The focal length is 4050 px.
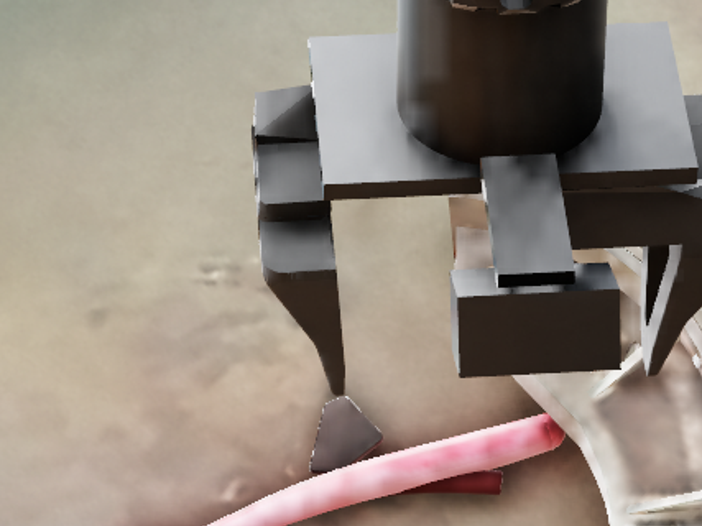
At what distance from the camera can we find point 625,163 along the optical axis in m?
1.101

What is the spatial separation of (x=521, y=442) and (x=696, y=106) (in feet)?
0.599

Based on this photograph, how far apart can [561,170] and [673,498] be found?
19.9 centimetres

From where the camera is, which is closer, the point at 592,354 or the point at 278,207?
the point at 592,354

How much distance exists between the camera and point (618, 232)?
1.115 metres

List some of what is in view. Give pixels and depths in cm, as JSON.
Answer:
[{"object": "small dark plate", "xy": [351, 428], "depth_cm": 132.3}, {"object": "red handled pliers", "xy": [471, 472], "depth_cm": 131.2}]

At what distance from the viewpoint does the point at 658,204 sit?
111.3cm

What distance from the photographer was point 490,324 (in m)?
1.043

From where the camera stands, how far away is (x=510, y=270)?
1.045 meters

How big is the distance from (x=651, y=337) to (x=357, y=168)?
0.395 feet

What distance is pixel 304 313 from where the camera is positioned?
1.130 meters

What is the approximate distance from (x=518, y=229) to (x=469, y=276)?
18 mm

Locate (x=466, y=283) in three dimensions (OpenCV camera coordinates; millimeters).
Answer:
(30, 5, 1051)

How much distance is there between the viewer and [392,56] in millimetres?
1137

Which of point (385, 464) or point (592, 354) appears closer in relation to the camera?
point (592, 354)

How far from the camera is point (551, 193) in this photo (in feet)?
3.506

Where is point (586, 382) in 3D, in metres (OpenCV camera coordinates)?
(0.075, 0.038, 1.289)

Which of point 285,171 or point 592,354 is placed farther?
point 285,171
